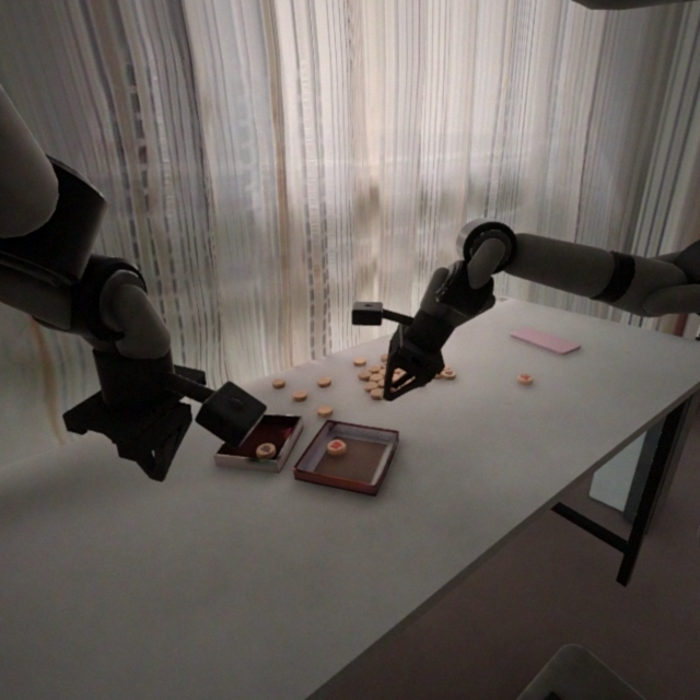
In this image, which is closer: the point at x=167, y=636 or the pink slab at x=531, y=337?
the point at x=167, y=636

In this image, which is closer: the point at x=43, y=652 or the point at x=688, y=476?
the point at x=43, y=652

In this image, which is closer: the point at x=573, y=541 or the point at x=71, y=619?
the point at x=71, y=619

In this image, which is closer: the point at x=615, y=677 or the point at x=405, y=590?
the point at x=405, y=590

